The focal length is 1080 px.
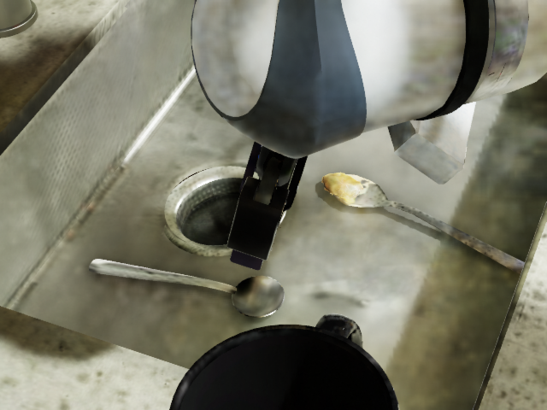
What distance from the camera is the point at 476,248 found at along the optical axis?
2.847 feet

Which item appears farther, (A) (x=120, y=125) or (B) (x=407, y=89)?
(A) (x=120, y=125)

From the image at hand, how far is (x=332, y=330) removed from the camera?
0.451m

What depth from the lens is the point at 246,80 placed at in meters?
0.441

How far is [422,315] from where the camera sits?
0.835 meters

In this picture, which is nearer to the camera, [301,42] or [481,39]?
[301,42]

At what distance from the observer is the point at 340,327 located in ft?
1.484

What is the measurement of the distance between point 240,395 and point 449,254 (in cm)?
45.5

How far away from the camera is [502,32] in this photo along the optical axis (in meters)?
0.472

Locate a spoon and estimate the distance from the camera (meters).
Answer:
(262, 294), 0.857 meters

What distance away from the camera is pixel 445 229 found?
880 mm

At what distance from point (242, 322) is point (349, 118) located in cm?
41.8

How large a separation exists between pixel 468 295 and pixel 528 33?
394mm

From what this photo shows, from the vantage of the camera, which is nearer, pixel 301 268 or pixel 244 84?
pixel 244 84

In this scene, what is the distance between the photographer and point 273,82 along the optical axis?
434 mm

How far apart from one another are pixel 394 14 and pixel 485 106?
579mm

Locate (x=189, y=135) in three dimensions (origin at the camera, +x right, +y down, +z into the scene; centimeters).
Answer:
(-7.8, -6.4, 100.2)

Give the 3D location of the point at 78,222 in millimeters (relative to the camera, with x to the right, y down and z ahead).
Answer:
(-167, 15, 928)
